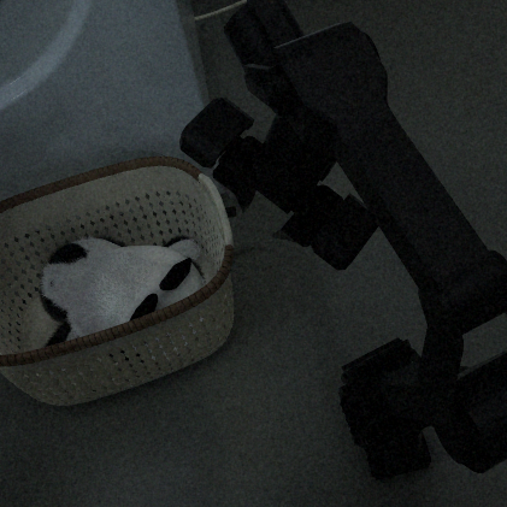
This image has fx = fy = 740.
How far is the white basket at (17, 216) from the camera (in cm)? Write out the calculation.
Physical size ≈ 25.7 cm
Opposite edges: (57, 180), (126, 388)
Size in pixels = √((126 − 57)² + (388 − 180)²) = 219 px
Distance = focal length × physical size / size in pixels = 740 × 25.7 / 219 = 86.8 cm
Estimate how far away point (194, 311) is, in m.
0.788
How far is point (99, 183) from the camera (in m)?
0.887
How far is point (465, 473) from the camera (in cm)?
79.0
